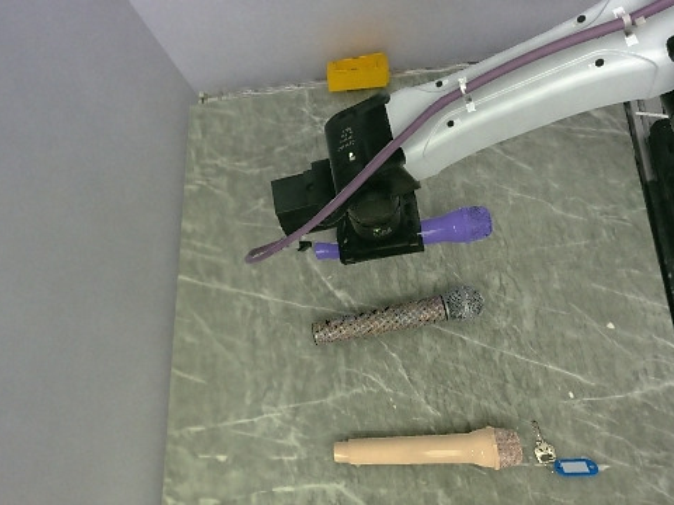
1. How distant is the peach microphone at pixel <472, 450> from the glittery microphone at pixel <368, 321>?
202 mm
2. What depth does the camera see the glittery microphone at pixel <368, 321> at?
619 mm
3. Which one is more in the foreground, the peach microphone at pixel <472, 450> or the spot at <608, 9>?
the spot at <608, 9>
4. Compute the depth of the purple microphone at pixel <465, 222> in camera coordinates.
573 mm
5. does the spot at <357, 157> sit closer to the lens than the blue keyring tag at pixel <584, 467> does
Write 1 for yes and 0 for no.
1
